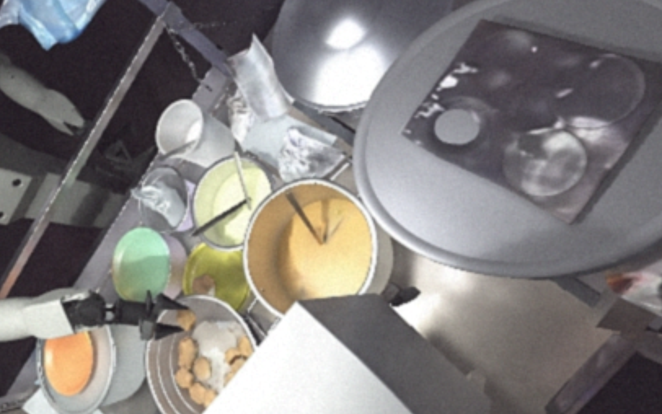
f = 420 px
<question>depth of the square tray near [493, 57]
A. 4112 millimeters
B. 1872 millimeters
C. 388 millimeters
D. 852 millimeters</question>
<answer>D.</answer>
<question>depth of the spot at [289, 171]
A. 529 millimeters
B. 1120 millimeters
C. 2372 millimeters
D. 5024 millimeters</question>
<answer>B.</answer>
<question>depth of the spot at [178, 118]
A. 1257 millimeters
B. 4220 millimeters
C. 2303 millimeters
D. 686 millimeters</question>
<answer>A.</answer>
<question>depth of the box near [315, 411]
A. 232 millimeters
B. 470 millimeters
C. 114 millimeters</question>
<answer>B.</answer>
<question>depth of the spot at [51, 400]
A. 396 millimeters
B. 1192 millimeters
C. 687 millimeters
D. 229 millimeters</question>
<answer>B.</answer>
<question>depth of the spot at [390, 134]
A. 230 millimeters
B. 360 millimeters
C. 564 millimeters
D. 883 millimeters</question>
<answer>D.</answer>
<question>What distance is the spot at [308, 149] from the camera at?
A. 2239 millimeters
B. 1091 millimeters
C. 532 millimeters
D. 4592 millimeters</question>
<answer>B.</answer>
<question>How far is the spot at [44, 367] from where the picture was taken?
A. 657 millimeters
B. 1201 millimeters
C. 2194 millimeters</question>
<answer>B.</answer>
